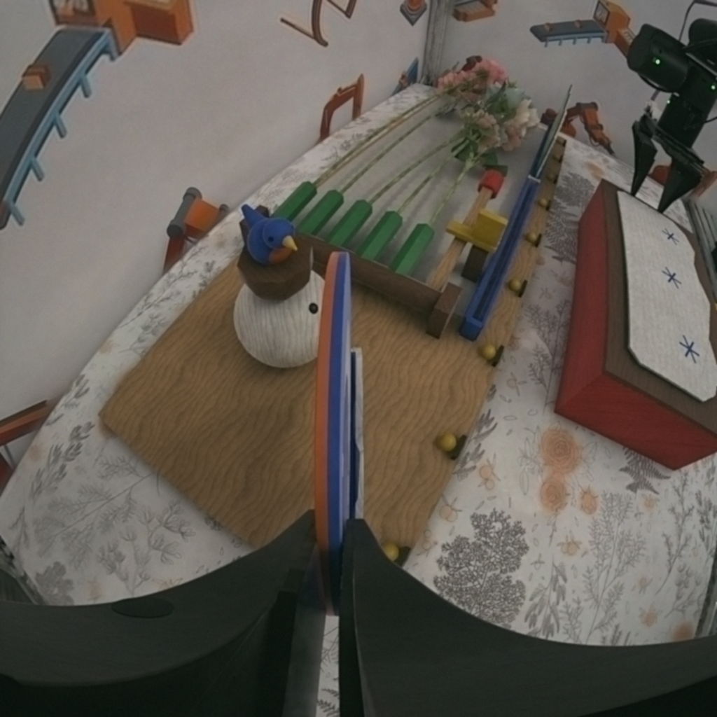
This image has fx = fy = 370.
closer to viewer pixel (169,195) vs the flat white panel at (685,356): flat white panel at (685,356)
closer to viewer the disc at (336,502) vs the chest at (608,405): disc
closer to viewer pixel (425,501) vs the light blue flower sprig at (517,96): pixel (425,501)
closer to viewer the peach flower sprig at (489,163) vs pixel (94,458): pixel (94,458)
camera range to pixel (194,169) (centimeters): 35
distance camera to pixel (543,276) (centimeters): 39
